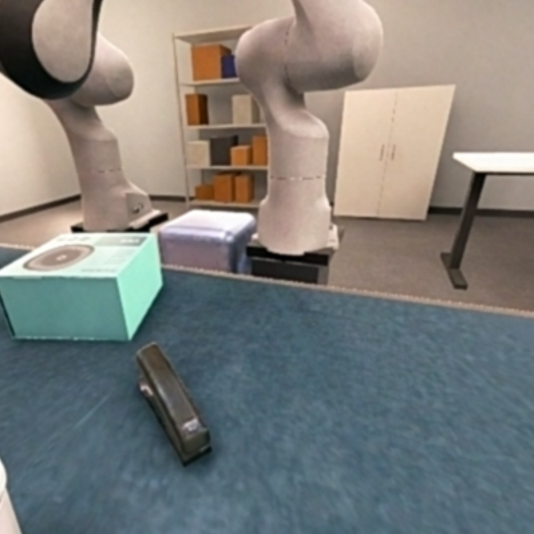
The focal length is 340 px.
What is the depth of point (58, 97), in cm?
36.8
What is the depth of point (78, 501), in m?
0.263
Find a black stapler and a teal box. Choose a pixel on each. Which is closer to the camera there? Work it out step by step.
Black stapler: pixel (162, 394), depth: about 29.6 cm
Teal box: pixel (106, 293), depth: about 42.6 cm
Comparison: 29.6 < 42.6
Closer: black stapler
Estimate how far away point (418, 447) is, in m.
0.295
